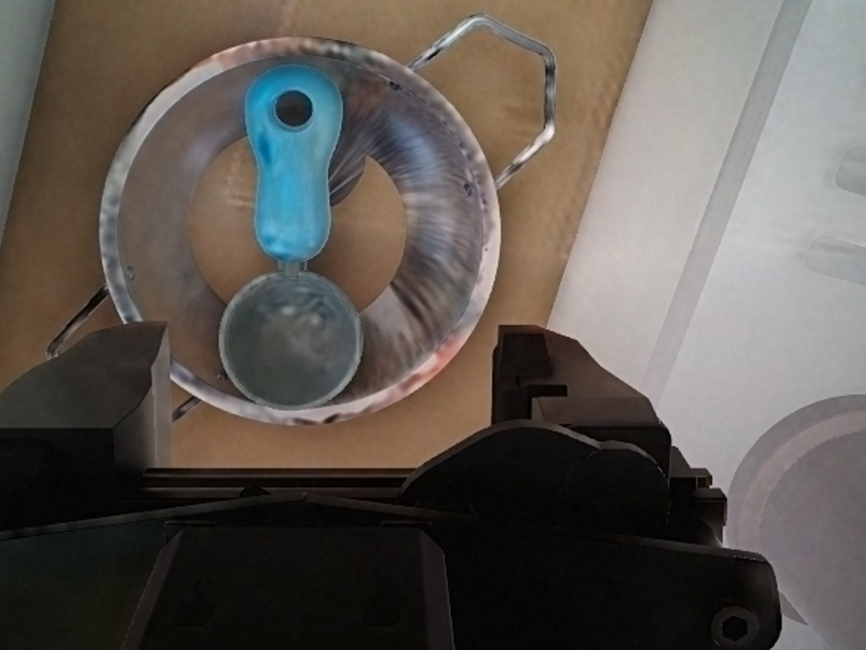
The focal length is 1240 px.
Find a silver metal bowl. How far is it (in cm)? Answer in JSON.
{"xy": [427, 316], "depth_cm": 32.8}
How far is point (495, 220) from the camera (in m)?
0.306
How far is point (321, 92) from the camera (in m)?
0.294
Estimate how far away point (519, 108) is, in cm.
33.0
